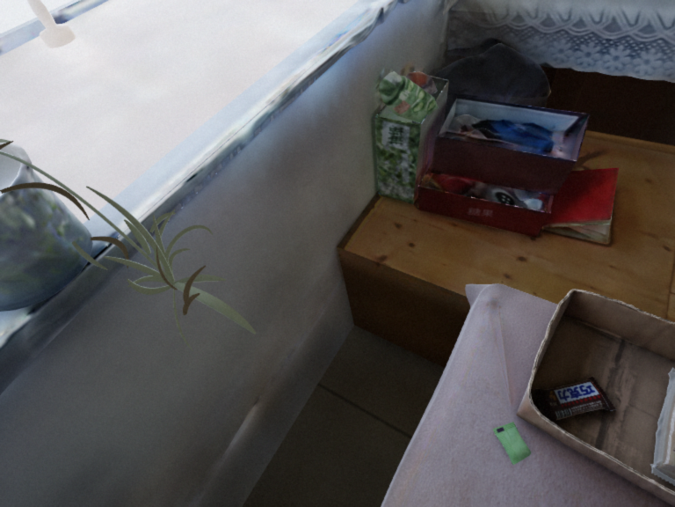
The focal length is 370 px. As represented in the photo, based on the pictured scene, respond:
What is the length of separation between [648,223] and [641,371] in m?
0.619

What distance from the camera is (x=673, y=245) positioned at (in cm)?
85.2

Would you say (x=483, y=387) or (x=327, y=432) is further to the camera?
(x=327, y=432)

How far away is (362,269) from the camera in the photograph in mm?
1005

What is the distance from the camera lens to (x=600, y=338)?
487mm

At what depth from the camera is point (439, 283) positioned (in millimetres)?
874

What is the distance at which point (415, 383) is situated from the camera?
46.89 inches

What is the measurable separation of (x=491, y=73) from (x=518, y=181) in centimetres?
32.5

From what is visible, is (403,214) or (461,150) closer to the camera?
(461,150)

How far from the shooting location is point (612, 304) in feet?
1.498

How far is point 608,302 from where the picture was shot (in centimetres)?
45.8

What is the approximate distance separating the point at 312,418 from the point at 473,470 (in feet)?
2.715

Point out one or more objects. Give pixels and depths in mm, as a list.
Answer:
- light green candy (515, 444): 430 mm
- dark red storage box (468, 177): 942 mm
- brown chocolate bar (556, 403): 433 mm
- brown cardboard box (573, 338): 492 mm

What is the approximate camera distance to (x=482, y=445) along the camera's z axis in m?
0.437

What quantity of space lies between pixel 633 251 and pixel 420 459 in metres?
0.758

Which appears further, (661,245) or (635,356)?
(661,245)

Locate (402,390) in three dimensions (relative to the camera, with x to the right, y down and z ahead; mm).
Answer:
(209, 435, 1183)

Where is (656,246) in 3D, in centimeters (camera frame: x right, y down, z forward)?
(73.5, -1.7, 85.7)
